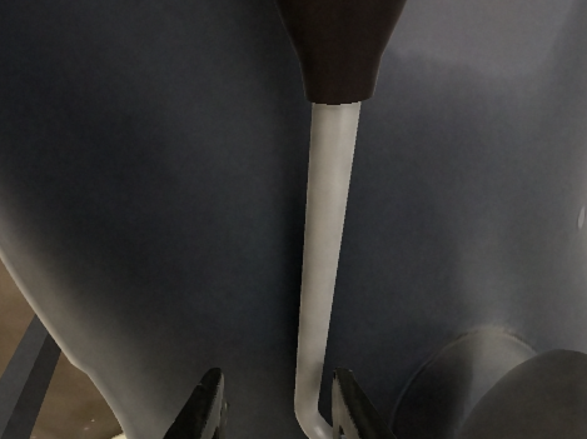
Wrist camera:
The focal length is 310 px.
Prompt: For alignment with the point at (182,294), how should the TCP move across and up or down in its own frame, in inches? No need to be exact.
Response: Move 1 in left and 1 in up.

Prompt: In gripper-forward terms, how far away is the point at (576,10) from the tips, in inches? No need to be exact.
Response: Something like 2 in.

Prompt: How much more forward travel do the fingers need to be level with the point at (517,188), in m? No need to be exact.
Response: Close to 0.05 m.

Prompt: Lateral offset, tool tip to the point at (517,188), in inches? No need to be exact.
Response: I'd say 4 in right.

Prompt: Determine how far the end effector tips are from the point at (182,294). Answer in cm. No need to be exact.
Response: About 4 cm from the point at (182,294).

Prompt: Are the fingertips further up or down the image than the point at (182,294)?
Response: The fingertips are further down in the image.

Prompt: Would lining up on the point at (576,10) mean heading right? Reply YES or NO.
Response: YES

